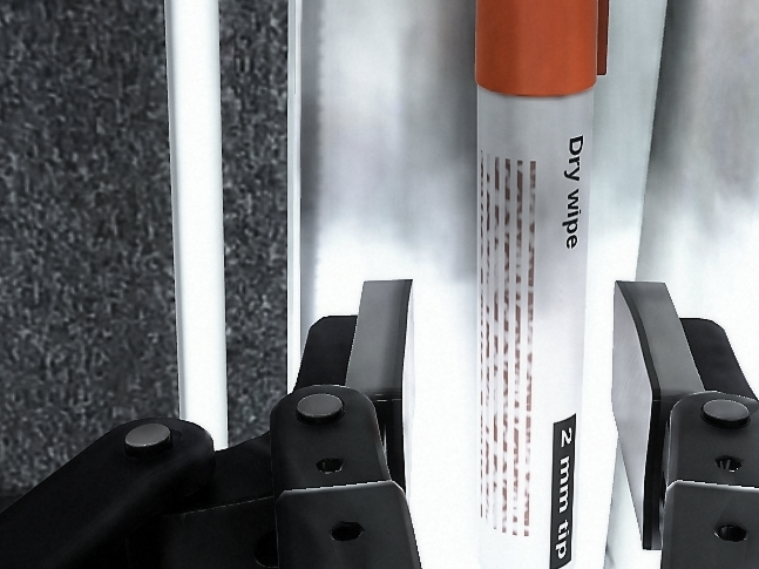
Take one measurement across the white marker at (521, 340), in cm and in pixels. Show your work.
True size ≈ 1.8 cm
Edges: (477, 340), (584, 340)
Size in the image = 584 - 477 = 107 px
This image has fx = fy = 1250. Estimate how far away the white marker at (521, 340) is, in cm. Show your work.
Distance from the camera = focal length * true size / size in the image = 1250 * 1.8 / 107 = 21.0 cm
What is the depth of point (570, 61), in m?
0.185
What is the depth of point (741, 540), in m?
0.112
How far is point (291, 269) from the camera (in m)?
0.196
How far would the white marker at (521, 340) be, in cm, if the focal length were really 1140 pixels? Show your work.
Distance from the camera = focal length * true size / size in the image = 1140 * 1.8 / 107 = 19.2 cm
